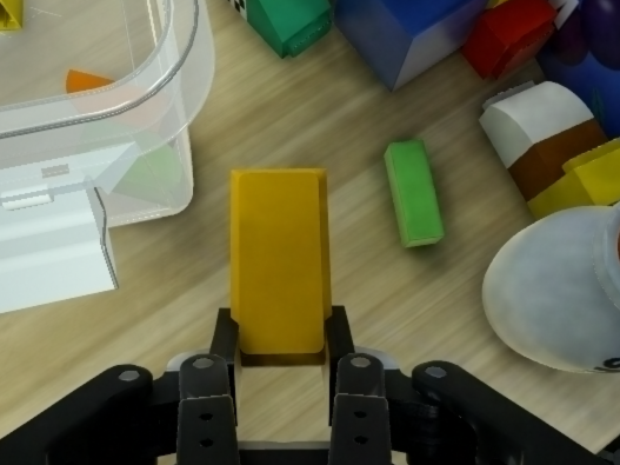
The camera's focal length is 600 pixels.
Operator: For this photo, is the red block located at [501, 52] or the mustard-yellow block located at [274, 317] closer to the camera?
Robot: The mustard-yellow block
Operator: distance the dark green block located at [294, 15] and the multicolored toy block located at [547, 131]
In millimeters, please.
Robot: Roughly 130 mm
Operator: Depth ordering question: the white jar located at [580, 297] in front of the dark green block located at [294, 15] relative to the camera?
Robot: Yes
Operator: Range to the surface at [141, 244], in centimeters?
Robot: Roughly 28.5 cm
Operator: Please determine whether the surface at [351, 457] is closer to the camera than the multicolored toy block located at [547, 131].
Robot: Yes
